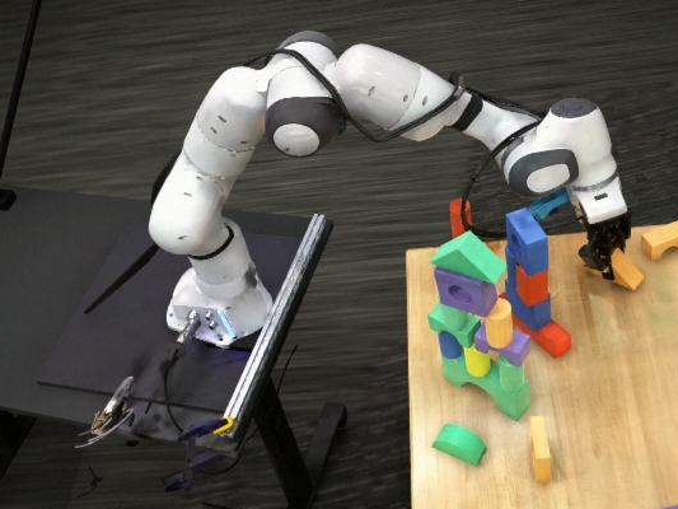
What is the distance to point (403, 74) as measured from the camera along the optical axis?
133.9cm

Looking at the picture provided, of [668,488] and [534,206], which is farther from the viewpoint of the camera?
[534,206]

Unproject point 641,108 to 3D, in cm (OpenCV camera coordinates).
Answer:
(114.0, -54.8, 339.7)

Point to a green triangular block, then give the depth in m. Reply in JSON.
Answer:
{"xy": [456, 251], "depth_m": 1.224}

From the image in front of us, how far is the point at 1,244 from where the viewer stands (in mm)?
2174

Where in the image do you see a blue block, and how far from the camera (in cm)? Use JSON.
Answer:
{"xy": [527, 244], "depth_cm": 137.2}

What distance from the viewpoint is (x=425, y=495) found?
1408 mm

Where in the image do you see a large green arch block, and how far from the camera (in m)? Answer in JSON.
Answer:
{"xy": [522, 404], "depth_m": 1.449}

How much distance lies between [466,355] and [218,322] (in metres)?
0.58

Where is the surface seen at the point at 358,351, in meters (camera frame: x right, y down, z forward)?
(0.060, 0.307, 2.846)

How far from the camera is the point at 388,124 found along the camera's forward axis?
137.1cm

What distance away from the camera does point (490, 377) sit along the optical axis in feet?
4.74

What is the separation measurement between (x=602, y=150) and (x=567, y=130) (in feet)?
0.23

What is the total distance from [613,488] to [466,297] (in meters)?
0.38

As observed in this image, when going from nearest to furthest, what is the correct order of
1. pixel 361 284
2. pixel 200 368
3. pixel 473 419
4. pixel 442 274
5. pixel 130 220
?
pixel 442 274, pixel 473 419, pixel 200 368, pixel 130 220, pixel 361 284

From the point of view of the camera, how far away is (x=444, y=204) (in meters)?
3.23

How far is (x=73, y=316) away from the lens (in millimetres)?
1953

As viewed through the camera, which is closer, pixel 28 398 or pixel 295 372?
pixel 28 398

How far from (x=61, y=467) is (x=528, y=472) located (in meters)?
1.78

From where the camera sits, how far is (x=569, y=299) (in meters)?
1.62
